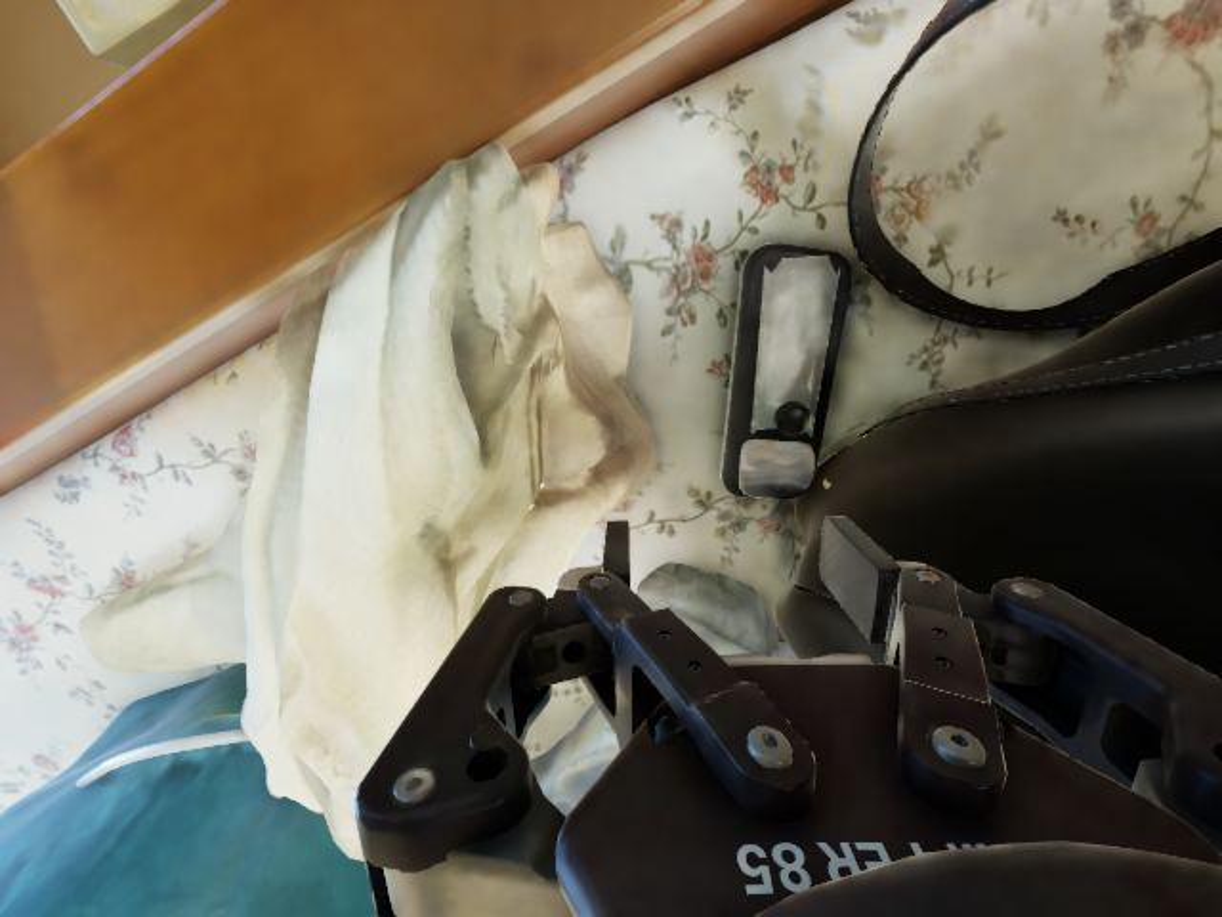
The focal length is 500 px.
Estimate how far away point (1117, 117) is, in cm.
24.8
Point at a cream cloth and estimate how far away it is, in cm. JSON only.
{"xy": [337, 579], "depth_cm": 16.8}
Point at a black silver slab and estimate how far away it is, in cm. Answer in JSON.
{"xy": [797, 390], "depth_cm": 27.4}
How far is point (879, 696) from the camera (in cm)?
8.6
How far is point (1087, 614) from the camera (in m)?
0.10
